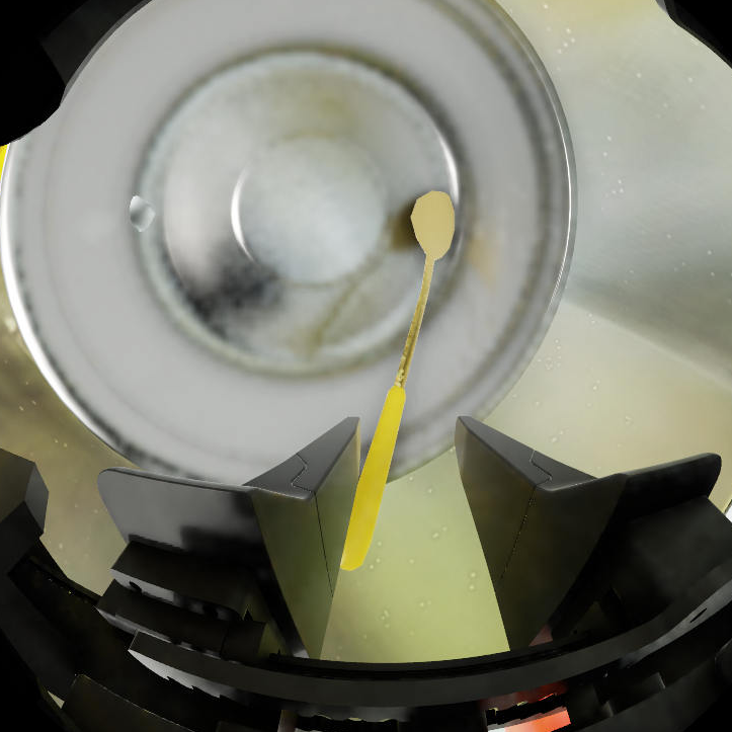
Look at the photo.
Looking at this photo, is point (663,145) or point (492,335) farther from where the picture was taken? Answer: point (492,335)
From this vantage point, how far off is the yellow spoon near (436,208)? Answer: roughly 0.171 metres
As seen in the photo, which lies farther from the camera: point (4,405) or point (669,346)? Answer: point (669,346)
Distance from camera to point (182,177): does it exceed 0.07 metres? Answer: yes
